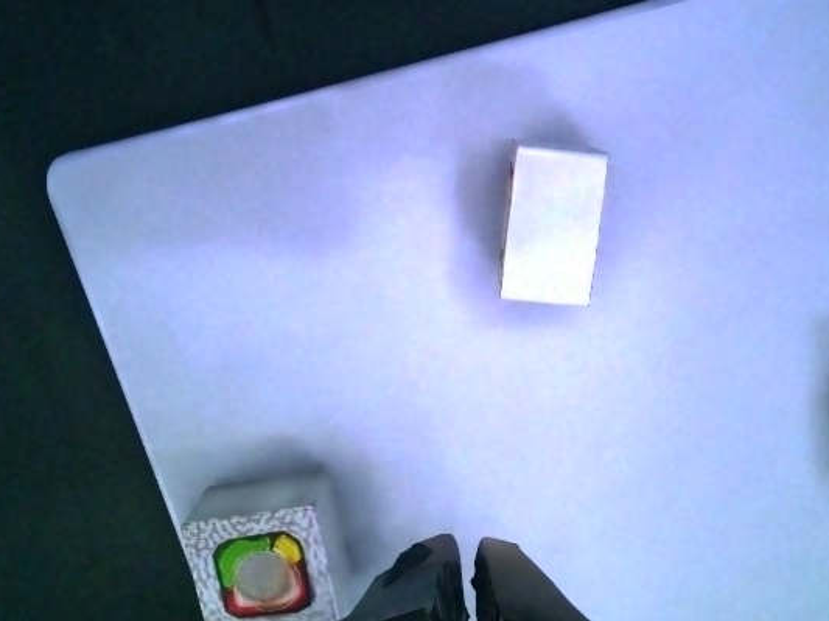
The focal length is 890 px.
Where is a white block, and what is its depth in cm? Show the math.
Position in the image: (559, 265)
Opposite edges: (542, 303), (560, 143)
Apparent size = sqrt((560 - 542)**2 + (303 - 143)**2) = 161 px
True size ~ 3.6 cm
Depth = focal length * true size / apparent size = 890 * 3.6 / 161 = 19.9 cm
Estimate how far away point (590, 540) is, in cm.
26.3
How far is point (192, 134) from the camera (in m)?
0.234
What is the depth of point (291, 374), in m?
0.251
